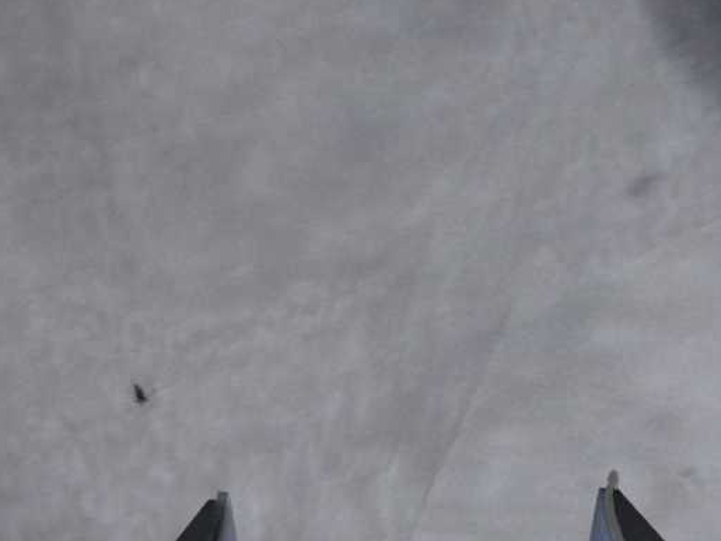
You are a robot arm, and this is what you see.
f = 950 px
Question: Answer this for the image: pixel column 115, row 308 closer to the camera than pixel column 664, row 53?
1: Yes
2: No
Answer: 2

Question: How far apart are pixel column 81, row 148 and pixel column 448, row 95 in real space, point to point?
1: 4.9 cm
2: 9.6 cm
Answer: 2

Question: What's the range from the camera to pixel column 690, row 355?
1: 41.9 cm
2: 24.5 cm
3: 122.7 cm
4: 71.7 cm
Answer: 2

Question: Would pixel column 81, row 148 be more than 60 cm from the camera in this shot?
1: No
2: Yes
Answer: 1

